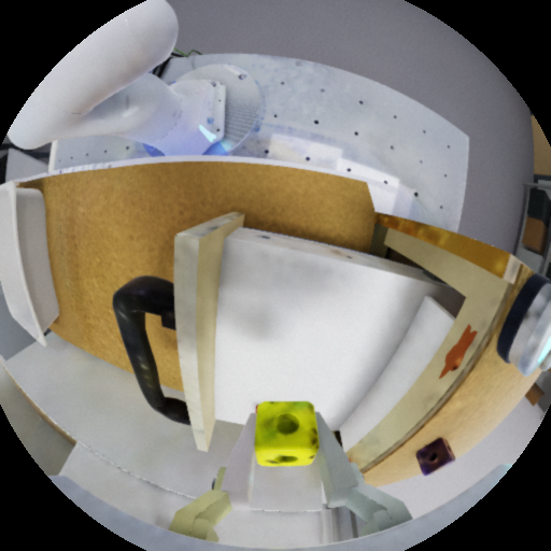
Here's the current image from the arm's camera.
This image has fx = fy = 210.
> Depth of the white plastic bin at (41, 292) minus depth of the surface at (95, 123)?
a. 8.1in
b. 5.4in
b.
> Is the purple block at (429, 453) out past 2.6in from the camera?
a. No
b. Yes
b.
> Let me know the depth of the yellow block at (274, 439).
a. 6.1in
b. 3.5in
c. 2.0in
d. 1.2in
b.
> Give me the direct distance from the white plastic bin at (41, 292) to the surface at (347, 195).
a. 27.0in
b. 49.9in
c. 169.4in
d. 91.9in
a.
